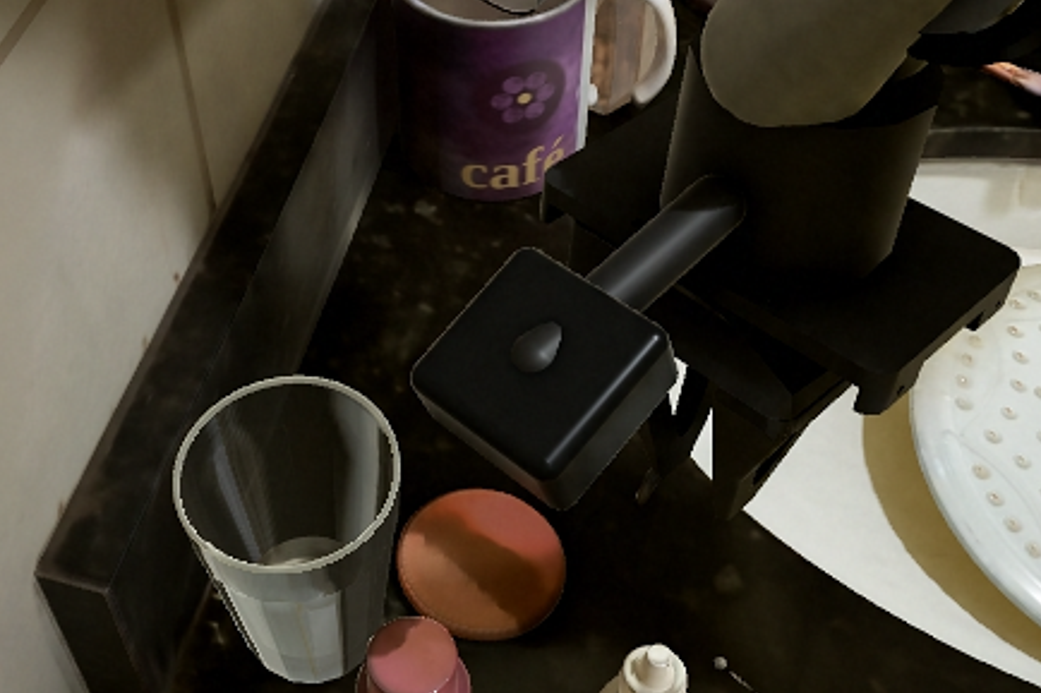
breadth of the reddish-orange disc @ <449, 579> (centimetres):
5.6
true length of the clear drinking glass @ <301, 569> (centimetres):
10.0
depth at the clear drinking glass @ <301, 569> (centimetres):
38.7
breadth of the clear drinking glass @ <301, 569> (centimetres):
6.0
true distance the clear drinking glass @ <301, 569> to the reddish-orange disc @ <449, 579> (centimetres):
10.0
